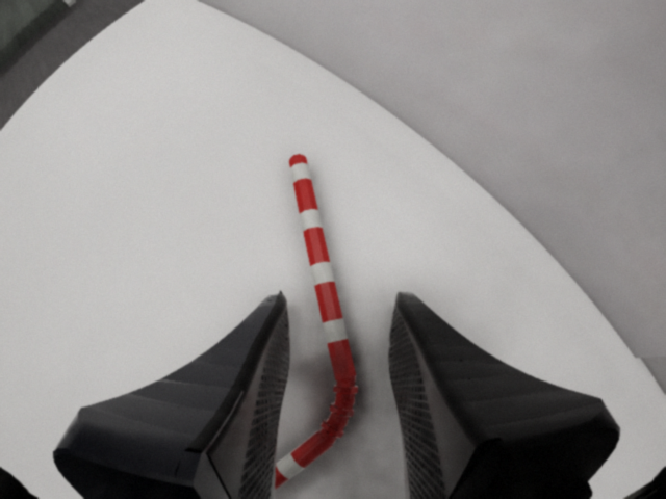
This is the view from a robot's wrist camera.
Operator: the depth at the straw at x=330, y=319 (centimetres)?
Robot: 10.6 centimetres
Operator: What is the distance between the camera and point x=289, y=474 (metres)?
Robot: 0.091 metres
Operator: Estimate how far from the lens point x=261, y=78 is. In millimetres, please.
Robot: 145 millimetres
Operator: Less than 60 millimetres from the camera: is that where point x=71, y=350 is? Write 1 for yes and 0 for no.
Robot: 0
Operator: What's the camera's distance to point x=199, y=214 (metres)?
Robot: 0.125 metres
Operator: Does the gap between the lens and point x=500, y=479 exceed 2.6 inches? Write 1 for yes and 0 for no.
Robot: 0
